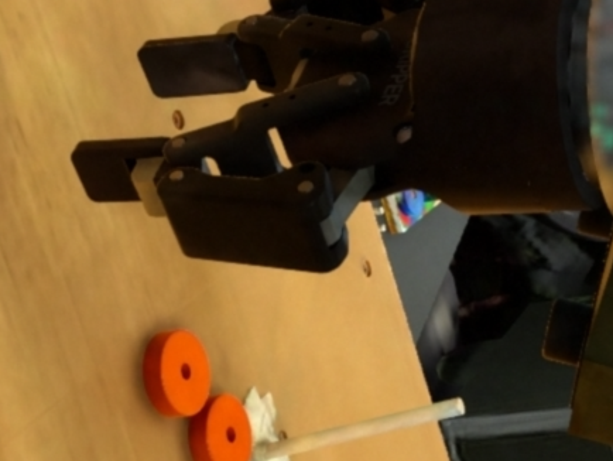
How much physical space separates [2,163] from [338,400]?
10.34 inches

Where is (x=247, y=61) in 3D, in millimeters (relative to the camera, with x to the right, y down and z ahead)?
(-21, -59, 583)

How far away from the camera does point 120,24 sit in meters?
0.721

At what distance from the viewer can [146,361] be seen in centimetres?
69.7

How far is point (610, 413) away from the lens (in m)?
0.517

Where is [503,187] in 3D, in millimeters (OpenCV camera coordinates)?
(59, -13, 497)

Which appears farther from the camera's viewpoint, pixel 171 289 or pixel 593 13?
pixel 171 289

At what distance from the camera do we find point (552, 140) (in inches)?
18.88

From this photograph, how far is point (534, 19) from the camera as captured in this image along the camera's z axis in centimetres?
48.2

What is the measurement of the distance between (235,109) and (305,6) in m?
0.205

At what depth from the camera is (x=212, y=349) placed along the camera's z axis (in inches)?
29.36

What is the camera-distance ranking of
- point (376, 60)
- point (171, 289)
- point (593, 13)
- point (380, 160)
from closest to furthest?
point (593, 13), point (380, 160), point (376, 60), point (171, 289)

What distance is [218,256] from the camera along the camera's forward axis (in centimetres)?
51.5

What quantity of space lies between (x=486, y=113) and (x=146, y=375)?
0.260 metres

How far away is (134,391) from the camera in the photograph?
69.2 centimetres

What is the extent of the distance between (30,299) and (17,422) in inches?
1.90

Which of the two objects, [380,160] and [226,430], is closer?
[380,160]

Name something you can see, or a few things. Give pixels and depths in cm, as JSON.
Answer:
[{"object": "peg stand", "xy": [263, 456], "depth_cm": 75.8}, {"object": "orange ring", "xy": [174, 357], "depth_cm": 70.1}]
